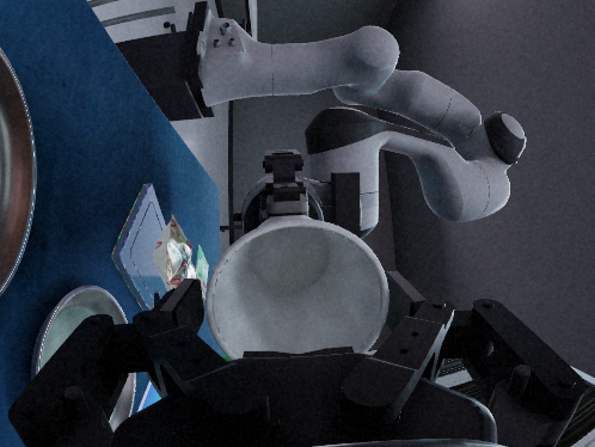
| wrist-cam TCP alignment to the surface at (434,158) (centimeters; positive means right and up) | (22.8, 6.9) |
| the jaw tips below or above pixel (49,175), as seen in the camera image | below |
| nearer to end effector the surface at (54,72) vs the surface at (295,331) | surface at (295,331) |
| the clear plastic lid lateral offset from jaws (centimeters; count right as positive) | -15.3 |
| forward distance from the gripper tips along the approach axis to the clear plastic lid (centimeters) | 12.8 |
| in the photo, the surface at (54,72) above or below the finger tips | above |
